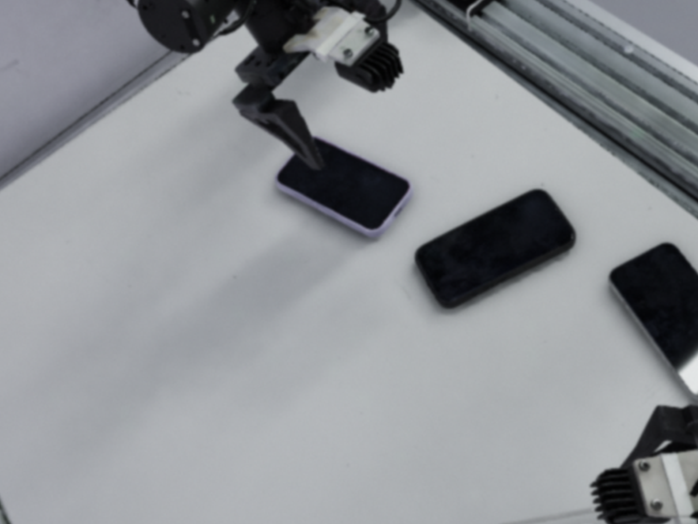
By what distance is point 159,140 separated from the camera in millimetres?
1069

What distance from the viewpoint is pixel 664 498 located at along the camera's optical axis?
555mm

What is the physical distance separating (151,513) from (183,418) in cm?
9.5

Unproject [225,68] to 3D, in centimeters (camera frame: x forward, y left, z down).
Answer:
(110.6, 15.6, -24.3)

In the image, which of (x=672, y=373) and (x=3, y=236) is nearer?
(x=672, y=373)

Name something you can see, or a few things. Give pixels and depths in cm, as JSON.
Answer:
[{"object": "black phone case", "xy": [544, 256], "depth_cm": 84.6}, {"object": "purple phone case", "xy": [383, 229], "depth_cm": 91.2}]

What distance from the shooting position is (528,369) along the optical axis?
804 mm

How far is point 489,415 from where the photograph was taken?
0.791m

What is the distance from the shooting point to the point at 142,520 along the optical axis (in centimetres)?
82.1

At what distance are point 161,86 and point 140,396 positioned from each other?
426 millimetres

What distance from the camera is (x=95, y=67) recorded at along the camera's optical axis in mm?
1121

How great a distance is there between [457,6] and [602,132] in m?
0.239

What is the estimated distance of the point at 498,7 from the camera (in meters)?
1.028

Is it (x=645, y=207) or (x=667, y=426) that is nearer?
(x=667, y=426)

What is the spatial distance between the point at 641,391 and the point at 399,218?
0.995 feet

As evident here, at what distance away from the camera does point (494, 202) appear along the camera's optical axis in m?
0.906

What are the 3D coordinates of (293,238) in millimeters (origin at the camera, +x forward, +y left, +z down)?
(945, 60, -25)

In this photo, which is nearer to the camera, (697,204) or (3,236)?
(697,204)
